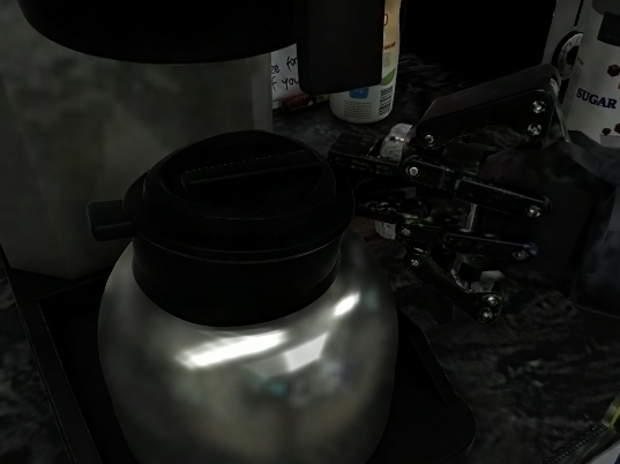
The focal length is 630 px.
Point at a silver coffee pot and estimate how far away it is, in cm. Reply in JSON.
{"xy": [312, 346], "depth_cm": 28.6}
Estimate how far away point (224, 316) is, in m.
0.28
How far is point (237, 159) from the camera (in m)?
0.30
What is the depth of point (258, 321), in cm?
28.3
